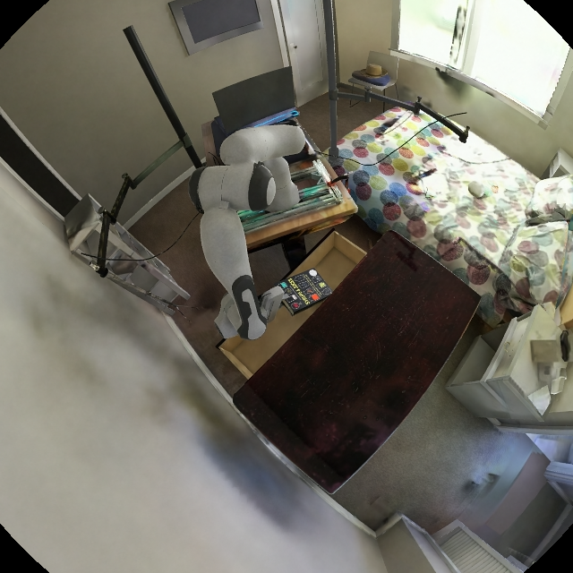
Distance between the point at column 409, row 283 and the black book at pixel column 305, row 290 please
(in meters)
0.411 meters.
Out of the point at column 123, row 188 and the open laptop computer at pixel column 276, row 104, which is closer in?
The point at column 123, row 188.
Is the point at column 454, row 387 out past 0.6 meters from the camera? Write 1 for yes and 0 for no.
1
